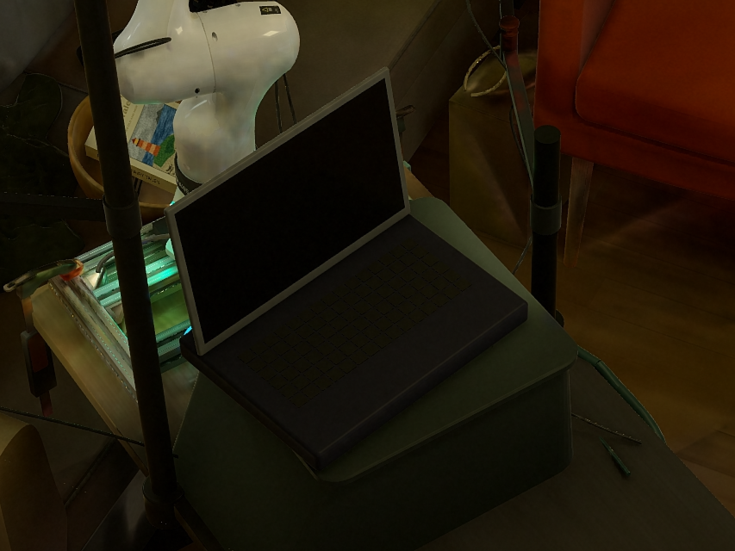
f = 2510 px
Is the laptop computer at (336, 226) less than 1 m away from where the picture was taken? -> No.
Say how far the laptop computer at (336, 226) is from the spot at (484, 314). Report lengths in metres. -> In the real scene, the laptop computer at (336, 226) and the spot at (484, 314) are separated by 0.22 m, point to point.
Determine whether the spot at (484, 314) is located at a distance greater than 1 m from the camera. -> Yes.
